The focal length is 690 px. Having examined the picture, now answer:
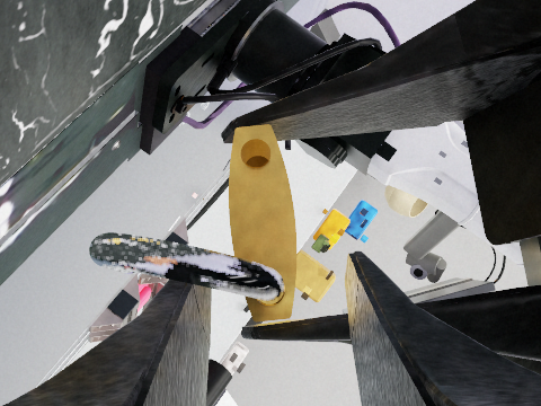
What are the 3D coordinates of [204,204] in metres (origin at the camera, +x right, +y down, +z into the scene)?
(-0.100, 0.002, 1.050)

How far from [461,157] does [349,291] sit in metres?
0.350

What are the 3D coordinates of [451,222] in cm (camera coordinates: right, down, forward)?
(25.7, 2.8, 97.7)

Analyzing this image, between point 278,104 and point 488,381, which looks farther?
point 278,104

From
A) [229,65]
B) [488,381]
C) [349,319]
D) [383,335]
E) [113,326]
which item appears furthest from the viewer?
[113,326]

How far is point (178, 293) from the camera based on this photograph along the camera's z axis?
0.119 m

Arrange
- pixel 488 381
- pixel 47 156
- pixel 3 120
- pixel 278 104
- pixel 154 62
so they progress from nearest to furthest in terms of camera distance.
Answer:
pixel 488 381 → pixel 278 104 → pixel 3 120 → pixel 47 156 → pixel 154 62

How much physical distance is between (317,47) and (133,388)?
0.453 metres

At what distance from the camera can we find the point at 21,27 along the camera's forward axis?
0.986ft

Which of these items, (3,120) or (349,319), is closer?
(349,319)

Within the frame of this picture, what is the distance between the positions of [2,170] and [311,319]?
26.4 cm

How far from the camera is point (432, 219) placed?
1.005 m

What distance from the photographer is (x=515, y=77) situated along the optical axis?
0.562 feet

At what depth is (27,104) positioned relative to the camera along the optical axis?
0.350m

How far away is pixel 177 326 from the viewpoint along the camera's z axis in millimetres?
107

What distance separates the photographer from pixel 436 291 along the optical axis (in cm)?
112.5

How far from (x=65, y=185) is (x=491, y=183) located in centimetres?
33.4

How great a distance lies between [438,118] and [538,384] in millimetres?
137

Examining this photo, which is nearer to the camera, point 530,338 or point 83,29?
point 530,338

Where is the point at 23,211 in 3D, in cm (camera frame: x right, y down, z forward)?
(-15.8, 0.5, 44.2)

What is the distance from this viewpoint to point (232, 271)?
0.403 feet

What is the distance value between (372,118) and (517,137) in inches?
1.65

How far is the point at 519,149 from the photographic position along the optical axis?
0.192 m
